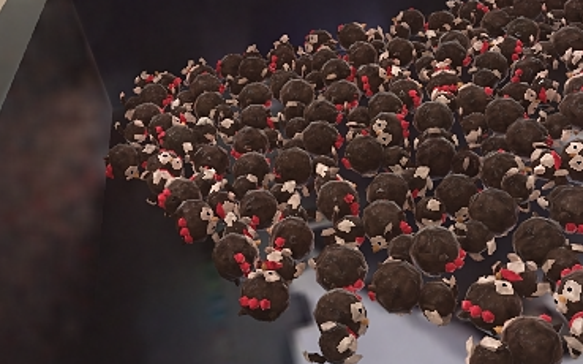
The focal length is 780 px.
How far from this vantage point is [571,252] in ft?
1.109

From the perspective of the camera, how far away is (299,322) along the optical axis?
1.170ft

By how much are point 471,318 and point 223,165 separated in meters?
0.192

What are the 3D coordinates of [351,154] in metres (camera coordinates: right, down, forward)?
(0.033, -0.016, 0.434)

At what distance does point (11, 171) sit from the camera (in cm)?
32.4

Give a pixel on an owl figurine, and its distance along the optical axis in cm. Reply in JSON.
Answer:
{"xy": [541, 91], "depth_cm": 46.6}

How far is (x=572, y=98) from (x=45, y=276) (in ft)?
0.957

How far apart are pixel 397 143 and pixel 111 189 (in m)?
0.181

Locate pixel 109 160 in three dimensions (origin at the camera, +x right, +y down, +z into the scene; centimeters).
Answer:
(-11.4, -1.4, 48.6)

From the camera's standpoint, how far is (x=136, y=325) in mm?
374

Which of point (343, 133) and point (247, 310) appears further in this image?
point (343, 133)

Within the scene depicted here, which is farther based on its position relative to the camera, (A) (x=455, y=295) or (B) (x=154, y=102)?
(B) (x=154, y=102)

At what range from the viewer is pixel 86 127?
0.489m

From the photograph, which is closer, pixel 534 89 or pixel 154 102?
pixel 534 89

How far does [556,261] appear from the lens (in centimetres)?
33.6

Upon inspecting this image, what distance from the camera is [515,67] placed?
49.4cm

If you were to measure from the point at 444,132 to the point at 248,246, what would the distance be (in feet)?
0.460

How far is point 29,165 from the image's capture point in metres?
0.350
